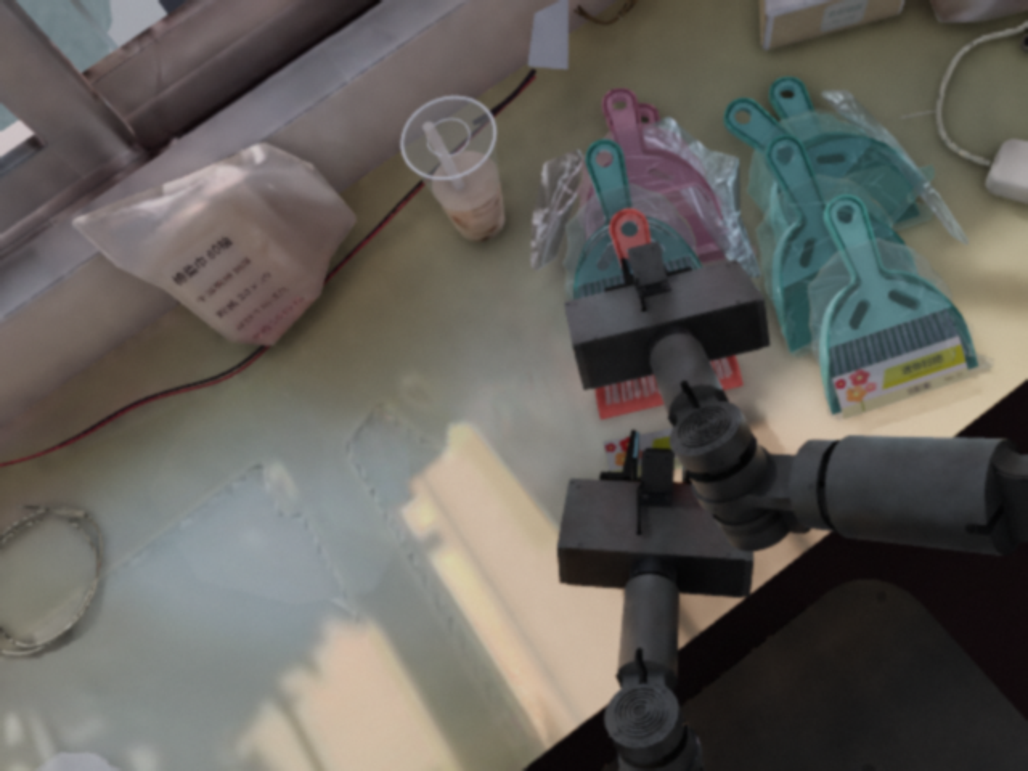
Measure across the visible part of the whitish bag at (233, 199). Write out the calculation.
True span ≈ 17.5 cm
Edges: (171, 294), (270, 144)
Span in pixels = √((270 − 171)² + (294 − 144)²) = 180 px
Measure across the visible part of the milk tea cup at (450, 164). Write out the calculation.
True span ≈ 13.7 cm
Edges: (444, 96), (457, 227)
Span in pixels = √((457 − 444)² + (227 − 96)²) = 132 px
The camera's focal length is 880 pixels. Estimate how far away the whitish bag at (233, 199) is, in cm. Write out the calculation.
Distance = focal length × true span / span in pixels = 880 × 17.5 / 180 = 85.6 cm
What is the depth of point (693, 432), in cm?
57.4
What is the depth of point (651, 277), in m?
0.74
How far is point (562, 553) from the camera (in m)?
0.70
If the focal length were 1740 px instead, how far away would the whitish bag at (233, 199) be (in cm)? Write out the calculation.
Distance = focal length × true span / span in pixels = 1740 × 17.5 / 180 = 169.2 cm
